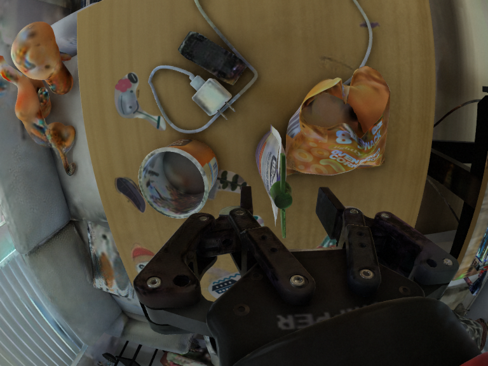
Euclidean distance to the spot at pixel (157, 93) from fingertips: 21 centimeters
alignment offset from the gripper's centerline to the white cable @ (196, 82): left: 8 centimeters, up: 9 centimeters
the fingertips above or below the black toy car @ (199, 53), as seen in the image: below
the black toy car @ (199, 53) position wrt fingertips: left: 8 centimeters, up: 12 centimeters, forward: 11 centimeters
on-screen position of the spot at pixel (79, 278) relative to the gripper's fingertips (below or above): below
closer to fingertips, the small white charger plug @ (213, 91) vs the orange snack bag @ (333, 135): the orange snack bag
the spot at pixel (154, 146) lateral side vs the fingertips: left
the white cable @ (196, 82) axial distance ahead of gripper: 12 centimeters
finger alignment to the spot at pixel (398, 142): right: 17 centimeters, up: 3 centimeters
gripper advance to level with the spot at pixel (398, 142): 10 centimeters
